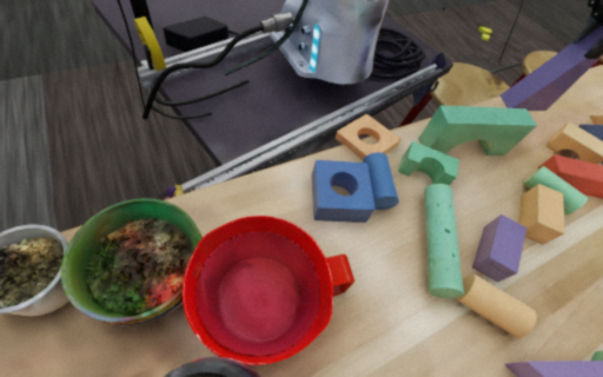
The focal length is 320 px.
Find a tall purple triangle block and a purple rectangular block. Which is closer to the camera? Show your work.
Tall purple triangle block: pixel (567, 70), depth ≈ 49.0 cm
Purple rectangular block: pixel (504, 251), depth ≈ 40.4 cm
Comparison: 40.4 < 49.0
Answer: purple rectangular block
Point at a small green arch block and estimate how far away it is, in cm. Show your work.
Location: (418, 153)
Edges: (402, 155), (456, 177)
Size in the image = √((456 - 402)² + (177 - 155)²) = 58 px
Actual size ≈ 8.3 cm
Depth = focal length × actual size / size in the image = 320 × 8.3 / 58 = 45.8 cm
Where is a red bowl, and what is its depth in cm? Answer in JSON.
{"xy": [260, 317], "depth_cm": 35.0}
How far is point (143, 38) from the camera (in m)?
0.541
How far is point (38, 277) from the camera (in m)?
0.305
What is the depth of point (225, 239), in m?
0.342
